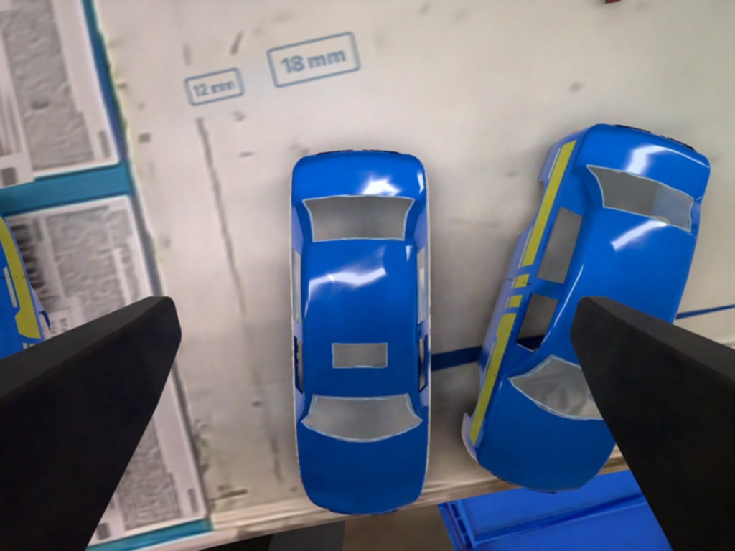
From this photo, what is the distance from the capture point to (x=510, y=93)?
15.6cm

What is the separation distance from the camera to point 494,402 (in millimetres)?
138

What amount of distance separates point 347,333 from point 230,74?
0.108 metres

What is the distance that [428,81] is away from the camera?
15.5 centimetres

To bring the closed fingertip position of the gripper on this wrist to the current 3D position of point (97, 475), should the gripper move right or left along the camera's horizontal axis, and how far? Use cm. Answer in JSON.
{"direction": "left", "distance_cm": 4.2}

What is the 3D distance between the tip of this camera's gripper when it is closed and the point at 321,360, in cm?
4.6

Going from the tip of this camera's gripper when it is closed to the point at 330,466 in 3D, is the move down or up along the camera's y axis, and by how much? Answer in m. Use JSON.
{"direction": "down", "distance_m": 0.055}

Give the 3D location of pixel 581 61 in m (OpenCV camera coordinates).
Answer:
(0.080, -0.080, 0.155)

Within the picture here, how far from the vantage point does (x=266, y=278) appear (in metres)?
0.161

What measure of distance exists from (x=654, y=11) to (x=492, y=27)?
6.0cm

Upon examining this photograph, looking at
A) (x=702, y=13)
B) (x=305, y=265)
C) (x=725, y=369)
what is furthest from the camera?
(x=702, y=13)

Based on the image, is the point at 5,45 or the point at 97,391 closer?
the point at 97,391

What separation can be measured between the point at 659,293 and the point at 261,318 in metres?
0.134

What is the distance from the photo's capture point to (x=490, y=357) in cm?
14.7

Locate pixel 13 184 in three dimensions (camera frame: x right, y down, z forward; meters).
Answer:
(-0.133, -0.034, 0.156)

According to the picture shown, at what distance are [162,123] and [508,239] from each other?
0.460ft

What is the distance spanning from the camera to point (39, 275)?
0.518 feet

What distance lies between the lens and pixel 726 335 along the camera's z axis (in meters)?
0.161

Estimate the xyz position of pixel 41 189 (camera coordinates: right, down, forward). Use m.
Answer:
(-0.124, -0.033, 0.157)

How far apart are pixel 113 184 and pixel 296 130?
0.243ft

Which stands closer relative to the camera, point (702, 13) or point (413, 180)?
point (413, 180)

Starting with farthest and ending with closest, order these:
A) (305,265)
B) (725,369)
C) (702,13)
(702,13) → (305,265) → (725,369)

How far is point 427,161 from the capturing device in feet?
0.518

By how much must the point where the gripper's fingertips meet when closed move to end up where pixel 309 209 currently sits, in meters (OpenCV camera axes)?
(-0.020, -0.030, 0.046)

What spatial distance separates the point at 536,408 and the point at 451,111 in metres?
0.111

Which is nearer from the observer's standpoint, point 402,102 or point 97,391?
point 97,391

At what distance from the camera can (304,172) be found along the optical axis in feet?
0.435
